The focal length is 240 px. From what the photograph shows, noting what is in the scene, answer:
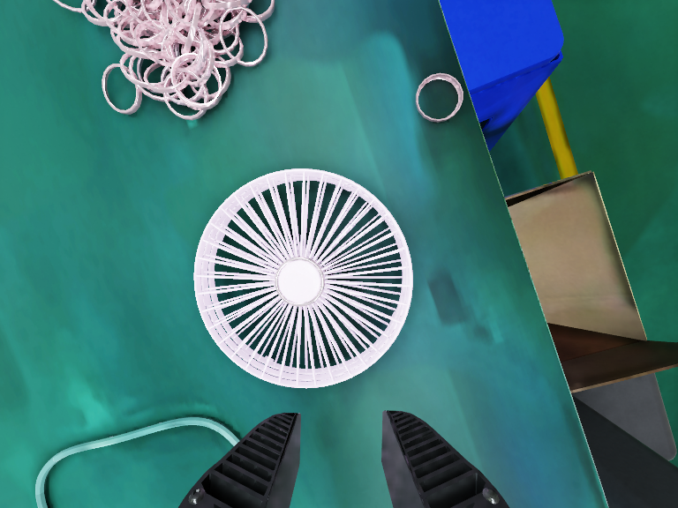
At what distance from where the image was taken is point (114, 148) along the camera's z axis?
179 millimetres

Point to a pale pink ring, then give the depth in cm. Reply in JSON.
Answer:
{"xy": [220, 24], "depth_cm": 15.5}

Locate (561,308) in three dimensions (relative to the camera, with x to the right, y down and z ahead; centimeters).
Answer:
(47.1, 11.5, 50.3)

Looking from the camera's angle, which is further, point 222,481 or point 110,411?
point 110,411

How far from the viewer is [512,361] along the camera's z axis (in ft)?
0.560

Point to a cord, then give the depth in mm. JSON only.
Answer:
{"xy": [232, 438], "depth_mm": 179}

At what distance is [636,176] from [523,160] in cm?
40.3

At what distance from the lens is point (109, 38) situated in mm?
176

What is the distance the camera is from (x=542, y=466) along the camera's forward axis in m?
0.173

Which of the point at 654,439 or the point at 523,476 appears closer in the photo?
the point at 523,476

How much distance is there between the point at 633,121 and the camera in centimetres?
84.9

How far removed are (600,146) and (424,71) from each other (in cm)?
115.6

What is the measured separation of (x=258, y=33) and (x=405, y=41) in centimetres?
10.5

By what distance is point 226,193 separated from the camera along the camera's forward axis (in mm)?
176

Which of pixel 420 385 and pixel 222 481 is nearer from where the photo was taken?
pixel 222 481

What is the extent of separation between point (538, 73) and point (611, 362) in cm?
56.5

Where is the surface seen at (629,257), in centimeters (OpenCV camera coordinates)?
(106.3, 1.5, 87.1)

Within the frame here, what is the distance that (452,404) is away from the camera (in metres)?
0.174

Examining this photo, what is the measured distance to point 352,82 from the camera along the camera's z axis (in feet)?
0.551
